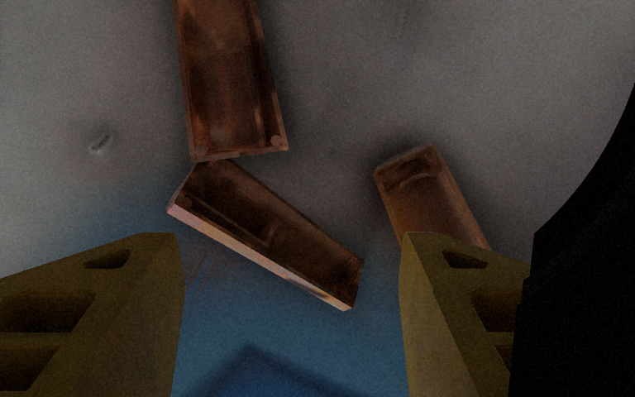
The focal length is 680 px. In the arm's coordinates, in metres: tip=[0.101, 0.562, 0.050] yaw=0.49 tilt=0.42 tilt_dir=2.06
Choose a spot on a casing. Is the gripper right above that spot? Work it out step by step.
Casing: at (331, 270)
Spot straight below the gripper: (299, 169)
Gap right in the picture: about 0.008 m
Gap up in the picture: about -0.026 m
Picture right, in the arm's axes = (cos(yaw), sin(yaw)) = (cos(0.49), sin(0.49)) = (0.882, 0.471)
Picture up, in the arm's axes = (-sin(yaw), cos(yaw)) = (-0.471, 0.882)
Move = gap right * picture right + gap up * picture up = 0.008 * (0.882, 0.471) + (-0.026) * (-0.471, 0.882) = (0.019, -0.019) m
Target = tip + move = (0.101, 0.562) + (0.019, -0.019) = (0.120, 0.543) m
Distance to move = sqrt(0.019^2 + (-0.019)^2) = 0.027 m
Lined up (within 0.02 m)? 0.027 >= 0.02, so no
